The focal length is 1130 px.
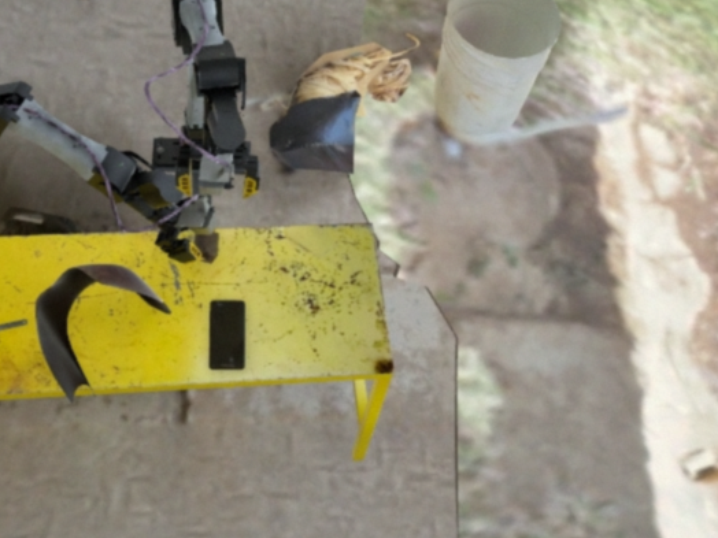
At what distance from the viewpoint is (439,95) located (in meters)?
3.455

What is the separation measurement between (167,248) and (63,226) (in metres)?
0.707

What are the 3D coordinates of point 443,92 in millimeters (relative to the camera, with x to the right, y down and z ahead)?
(255, -534, 3415)

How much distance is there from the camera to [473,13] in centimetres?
340.9

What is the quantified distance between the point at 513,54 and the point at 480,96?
294mm

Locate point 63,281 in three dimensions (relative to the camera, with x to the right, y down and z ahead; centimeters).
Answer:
(-55.9, 2.3, 214.6)

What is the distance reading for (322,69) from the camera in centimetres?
313.1

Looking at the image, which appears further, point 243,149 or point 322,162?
point 322,162

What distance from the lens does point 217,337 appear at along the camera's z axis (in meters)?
2.238

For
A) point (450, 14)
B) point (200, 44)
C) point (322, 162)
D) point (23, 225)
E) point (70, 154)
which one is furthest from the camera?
point (450, 14)

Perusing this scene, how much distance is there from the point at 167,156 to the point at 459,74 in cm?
115.0

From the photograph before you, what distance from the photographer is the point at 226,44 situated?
193.5cm

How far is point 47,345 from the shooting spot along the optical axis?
2094 millimetres

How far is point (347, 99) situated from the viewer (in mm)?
2996

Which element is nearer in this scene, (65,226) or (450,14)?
(65,226)

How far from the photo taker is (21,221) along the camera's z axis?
285.5 centimetres

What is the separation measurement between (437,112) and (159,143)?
128.5cm
